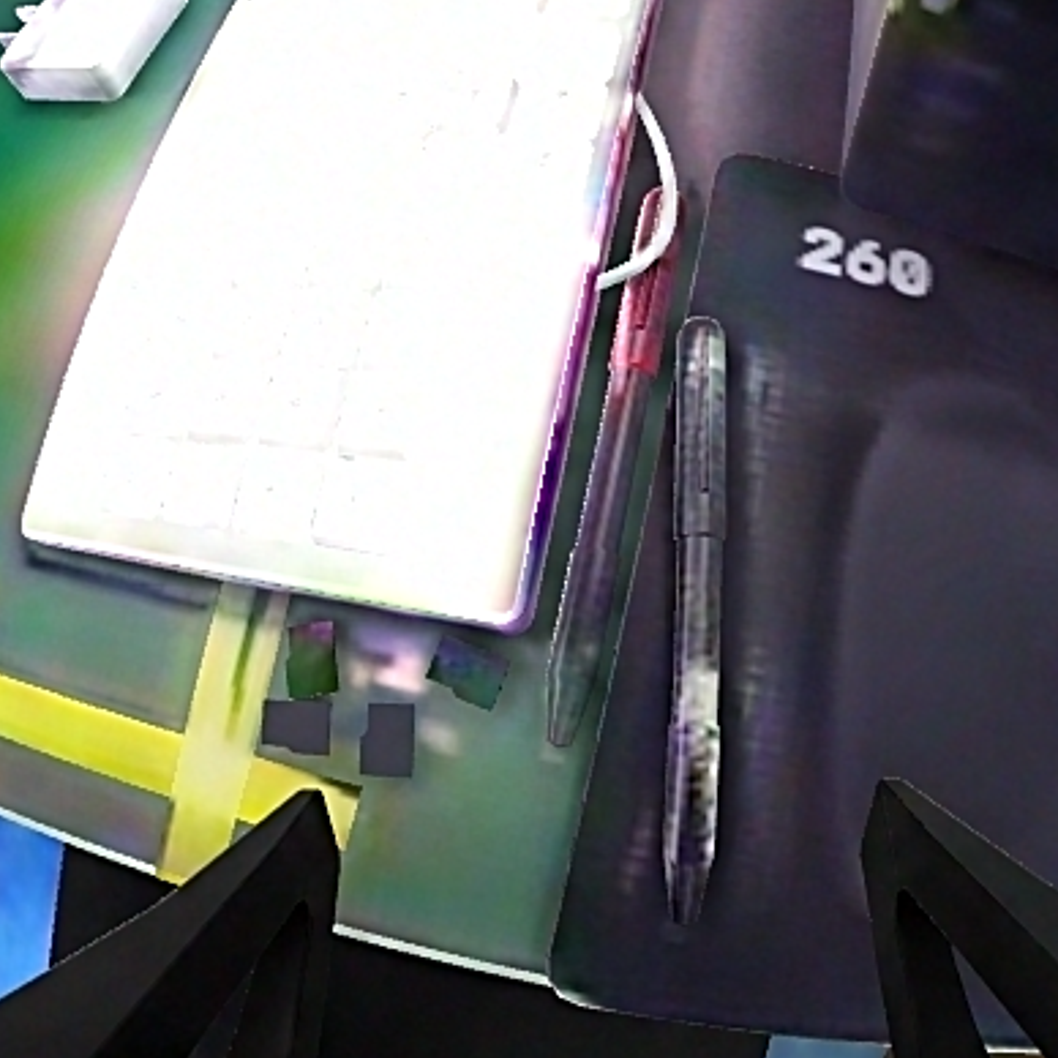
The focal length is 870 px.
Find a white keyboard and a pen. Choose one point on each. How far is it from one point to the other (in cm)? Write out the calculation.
White keyboard: at (407, 268), depth ≈ 16.9 cm
Pen: at (693, 674), depth ≈ 16.3 cm
Offset across the image ≈ 10.1 cm
Depth offset = 16.9 − 16.3 = 0.6 cm
Distance = √(offset across the image² + depth offset²) = √(10.1² + 0.6²) = 10.1 cm
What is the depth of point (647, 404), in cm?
17.8
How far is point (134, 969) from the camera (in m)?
0.06
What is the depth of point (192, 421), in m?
0.17
